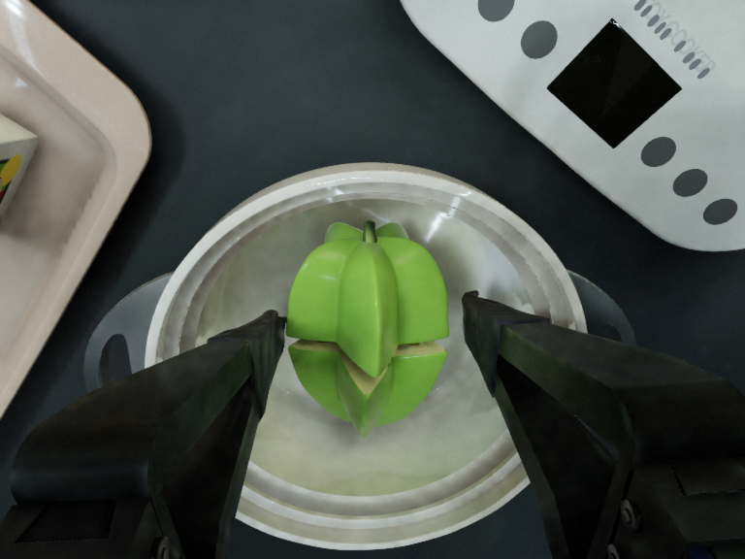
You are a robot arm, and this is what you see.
In the tool frame, what is the left/right and up/down move toward the spot at pixel 351,85? (Unit: inches) Slide 0.2 inches to the left and 2.4 inches up.
left or right to line up w/ the spot at pixel 487,119? Easy: right.
What vertical correction in the tool frame aligns the tool tip with the spot at pixel 487,119? (Unit: inches) Approximately 2.0 inches up.
What is the separation between the fingertips and the spot at pixel 275,165? (Unit: inches) About 2.3 inches.
From the tips of the fingers, how far forward along the approach axis is the spot at pixel 487,119? (Unit: inches) Still 1.4 inches.
Along the approach axis, how far is the spot at pixel 351,85 ahead of the jaws? (Unit: inches) Approximately 1.4 inches.
